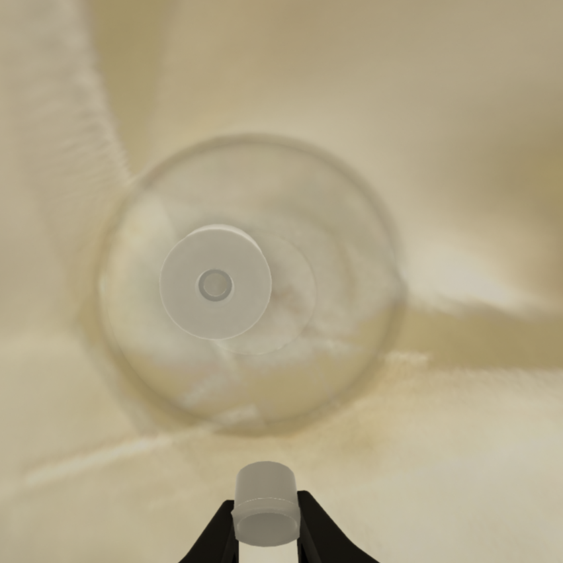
Input: What is the depth value of point [305, 155]? Use cm.
Output: It's 23.5 cm away.
Input: What is the depth value of the translucent cylinder at pixel [267, 493]? Use cm.
Output: It's 8.9 cm away.
Input: What is the depth value of point [499, 336]? Use cm.
Output: It's 15.8 cm away.
